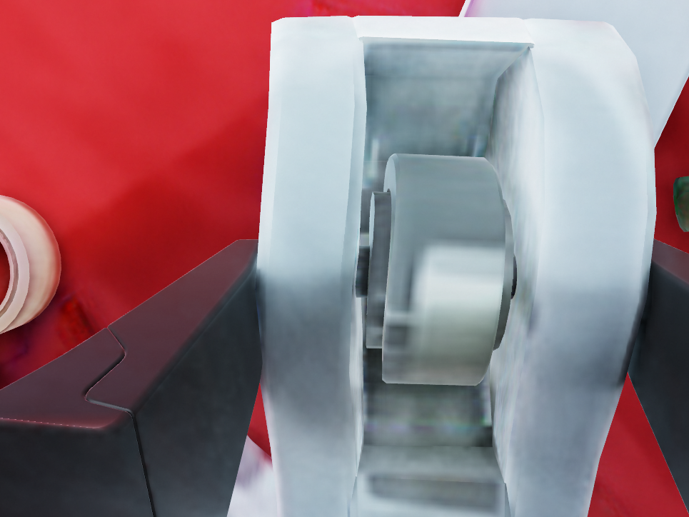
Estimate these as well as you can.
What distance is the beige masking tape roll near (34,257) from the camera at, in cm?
18.2 cm
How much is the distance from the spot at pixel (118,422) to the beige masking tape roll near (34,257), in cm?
13.6 cm
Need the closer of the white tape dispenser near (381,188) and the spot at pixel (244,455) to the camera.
The white tape dispenser near (381,188)
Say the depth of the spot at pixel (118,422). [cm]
6.0 cm
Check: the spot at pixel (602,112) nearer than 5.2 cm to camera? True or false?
False
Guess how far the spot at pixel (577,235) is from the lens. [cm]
9.3 cm
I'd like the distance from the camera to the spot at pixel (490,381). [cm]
13.0 cm
